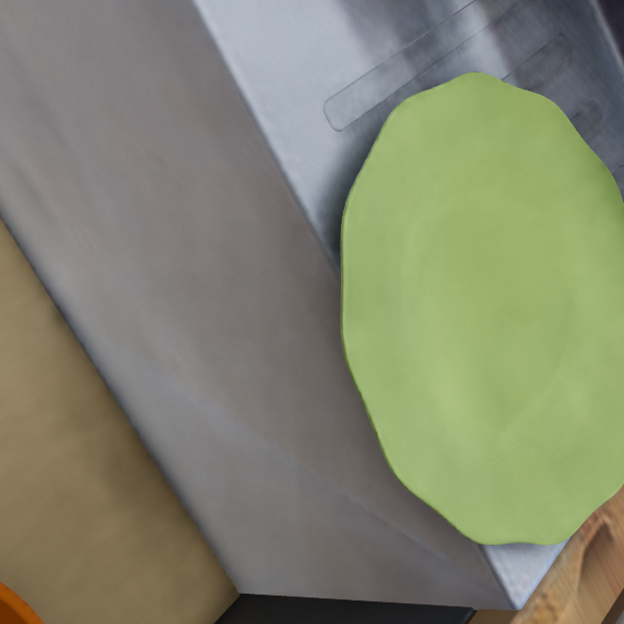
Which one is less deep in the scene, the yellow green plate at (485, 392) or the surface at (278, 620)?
yellow green plate at (485, 392)
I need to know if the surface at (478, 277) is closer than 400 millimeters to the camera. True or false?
True
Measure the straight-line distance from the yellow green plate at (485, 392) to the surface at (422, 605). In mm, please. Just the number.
54
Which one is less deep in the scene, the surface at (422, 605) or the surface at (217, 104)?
surface at (217, 104)
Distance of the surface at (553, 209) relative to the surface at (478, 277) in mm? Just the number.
29
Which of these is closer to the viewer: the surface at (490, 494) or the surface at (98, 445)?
surface at (490, 494)
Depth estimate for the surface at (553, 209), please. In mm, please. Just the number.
257
